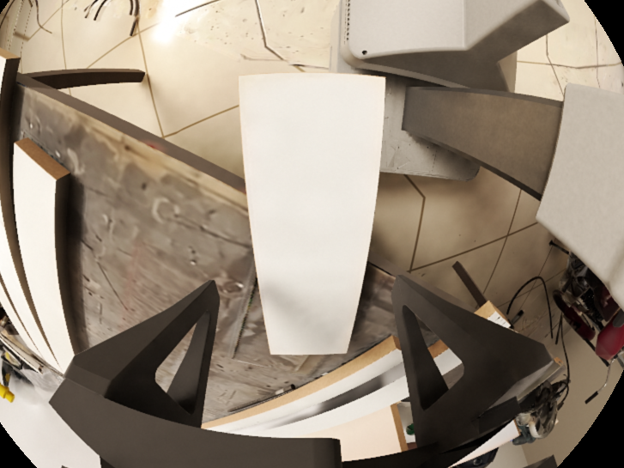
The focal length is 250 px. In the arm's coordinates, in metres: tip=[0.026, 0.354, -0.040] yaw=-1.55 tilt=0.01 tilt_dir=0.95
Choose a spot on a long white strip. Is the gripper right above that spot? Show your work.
Long white strip: at (45, 250)
Spot straight below the gripper: (304, 262)
Offset right in the image ≈ -0.215 m
Offset up in the image ≈ -0.001 m
Image right, in the arm's axes = (cos(yaw), sin(yaw)) = (cos(-1.55), sin(-1.55)) = (0.021, -1.000)
Image up, in the arm's axes = (-sin(yaw), cos(yaw)) = (1.000, 0.021)
Move = offset right × image right + offset up × image up = -0.215 × (0.021, -1.000) + (-0.001) × (1.000, 0.021) = (-0.006, 0.215) m
Goal = tip + move = (0.026, 0.354) + (-0.006, 0.215) = (0.020, 0.569) m
Length of the move = √((-0.006)² + 0.215²) = 0.215 m
Lined up (within 0.02 m)? 0.215 ≥ 0.02, so no
